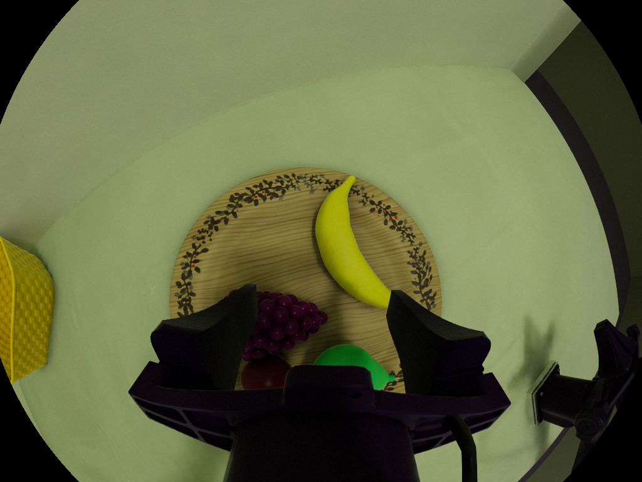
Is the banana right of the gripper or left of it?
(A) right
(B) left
A

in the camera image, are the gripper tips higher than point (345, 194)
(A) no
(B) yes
A

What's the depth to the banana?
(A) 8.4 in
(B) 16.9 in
A

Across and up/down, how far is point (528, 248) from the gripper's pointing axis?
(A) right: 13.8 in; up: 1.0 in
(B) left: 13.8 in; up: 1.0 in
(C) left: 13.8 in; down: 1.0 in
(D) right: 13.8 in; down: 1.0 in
D

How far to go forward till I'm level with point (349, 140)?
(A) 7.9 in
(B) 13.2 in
A

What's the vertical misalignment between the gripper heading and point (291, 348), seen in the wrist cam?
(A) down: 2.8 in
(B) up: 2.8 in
A

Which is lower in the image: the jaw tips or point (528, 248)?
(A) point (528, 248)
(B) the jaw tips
B

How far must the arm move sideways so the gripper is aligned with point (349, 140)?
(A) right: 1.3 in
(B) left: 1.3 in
A

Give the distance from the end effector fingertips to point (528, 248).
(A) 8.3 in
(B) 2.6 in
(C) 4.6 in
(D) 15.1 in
D

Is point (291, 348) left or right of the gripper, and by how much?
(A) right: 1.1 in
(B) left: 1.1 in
B

